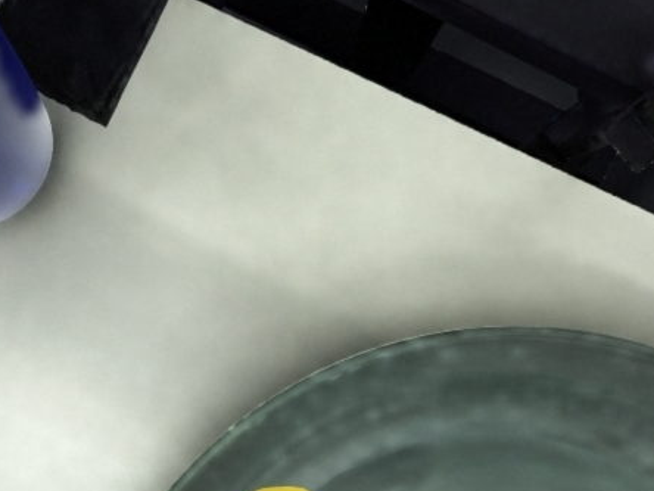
Along the camera's viewing axis, the spot at pixel (x=28, y=173) is 19.1 cm out.
Seen from the camera, the spot at pixel (x=452, y=264) lies at a depth of 22.7 cm.
Looking through the camera, the spot at pixel (x=180, y=314) is about 22.1 cm away.
The depth at the spot at pixel (x=165, y=74) is 22.6 cm.
The spot at pixel (x=508, y=210) appears at a camera distance of 22.9 cm.
The spot at pixel (x=114, y=154) sits 22.3 cm from the camera.
